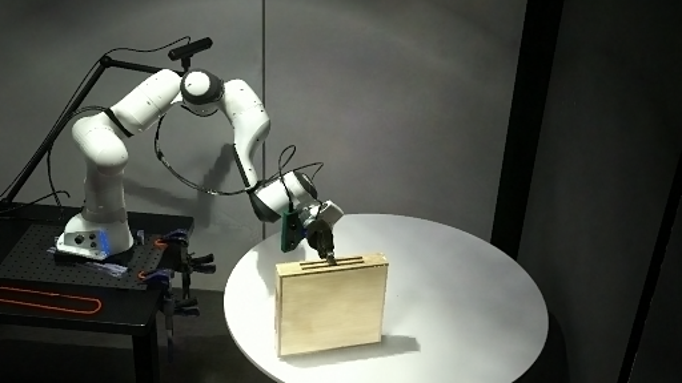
Q: What's the actual width of the wooden crate at (x=313, y=290)?
[A] 31 cm
[B] 15 cm
A: [A] 31 cm
Q: So how far away from us is the wooden crate at (x=313, y=290) in this picture?
[A] 733 cm
[B] 401 cm
[C] 220 cm
A: [C] 220 cm
